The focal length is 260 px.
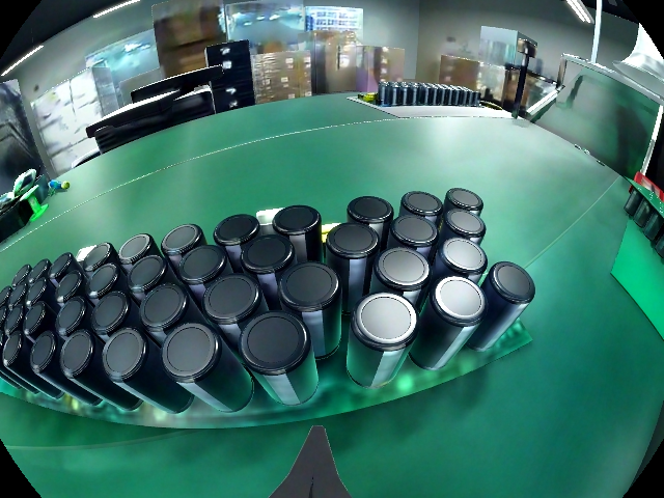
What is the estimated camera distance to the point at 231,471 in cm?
11.3

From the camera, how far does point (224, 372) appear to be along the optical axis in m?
0.113

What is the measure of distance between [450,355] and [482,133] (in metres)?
0.670

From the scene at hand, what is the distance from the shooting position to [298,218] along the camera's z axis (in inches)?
7.21

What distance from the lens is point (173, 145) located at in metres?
0.543

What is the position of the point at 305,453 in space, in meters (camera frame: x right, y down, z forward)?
(-0.009, 0.069, 0.070)

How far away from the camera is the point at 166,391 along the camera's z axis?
0.117m

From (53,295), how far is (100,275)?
82 millimetres

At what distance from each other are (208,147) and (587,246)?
71.6 centimetres

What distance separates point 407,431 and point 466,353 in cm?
7.3

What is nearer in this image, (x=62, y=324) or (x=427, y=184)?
(x=62, y=324)

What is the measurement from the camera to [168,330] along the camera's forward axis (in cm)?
11.9

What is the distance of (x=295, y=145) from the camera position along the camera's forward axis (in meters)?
0.467

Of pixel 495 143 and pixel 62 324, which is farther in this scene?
pixel 495 143

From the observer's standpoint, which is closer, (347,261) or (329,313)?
(329,313)

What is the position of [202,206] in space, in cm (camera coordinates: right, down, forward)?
(-17.3, -5.6, 32.2)

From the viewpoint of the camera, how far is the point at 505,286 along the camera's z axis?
0.133 metres
